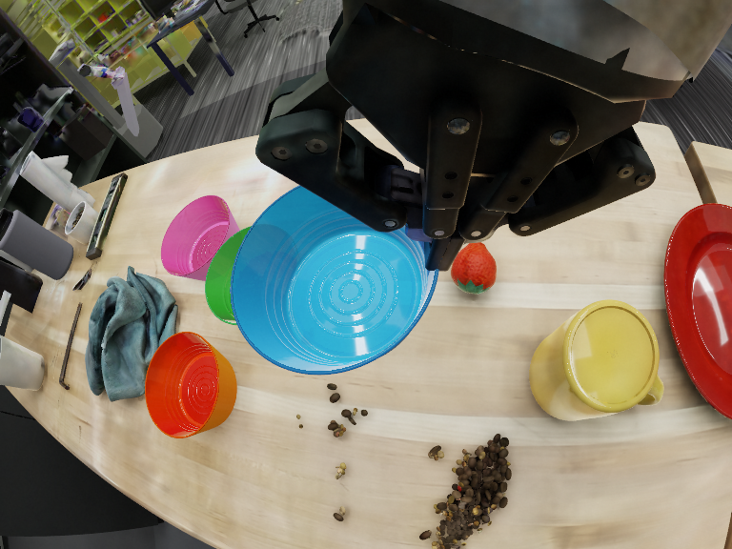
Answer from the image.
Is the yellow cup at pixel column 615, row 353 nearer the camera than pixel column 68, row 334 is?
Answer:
Yes
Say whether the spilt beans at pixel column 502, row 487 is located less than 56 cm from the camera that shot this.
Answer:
Yes
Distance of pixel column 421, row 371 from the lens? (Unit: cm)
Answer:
31.3
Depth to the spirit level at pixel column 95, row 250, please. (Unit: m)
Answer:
0.523
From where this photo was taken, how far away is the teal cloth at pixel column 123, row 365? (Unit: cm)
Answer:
36.4
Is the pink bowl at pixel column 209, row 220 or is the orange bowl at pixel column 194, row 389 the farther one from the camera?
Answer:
pink bowl
